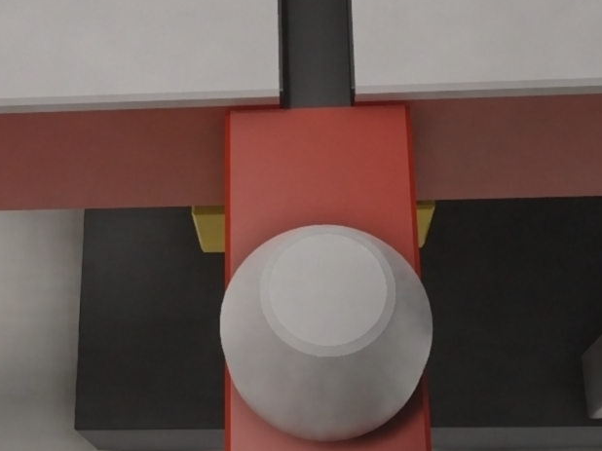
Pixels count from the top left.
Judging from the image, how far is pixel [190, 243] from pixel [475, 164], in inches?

3.2 in

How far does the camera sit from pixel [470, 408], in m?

0.137 m

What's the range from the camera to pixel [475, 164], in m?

0.068 m

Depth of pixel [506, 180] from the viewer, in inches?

2.8 in

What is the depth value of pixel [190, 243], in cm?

14.5 cm

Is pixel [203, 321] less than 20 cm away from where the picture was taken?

Yes

